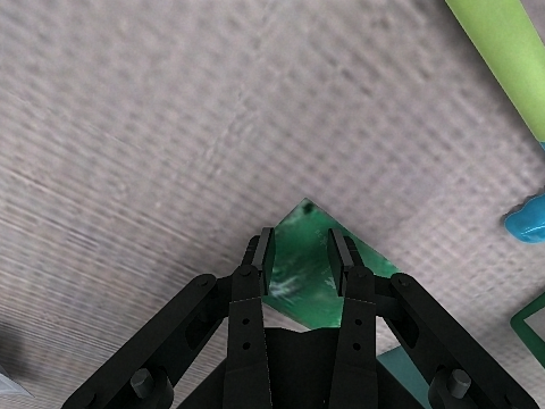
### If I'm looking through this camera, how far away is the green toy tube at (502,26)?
around 3.2 in

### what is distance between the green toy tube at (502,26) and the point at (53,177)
around 9.4 in

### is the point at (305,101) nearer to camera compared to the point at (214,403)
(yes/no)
no

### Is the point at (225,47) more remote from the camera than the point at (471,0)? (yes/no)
yes

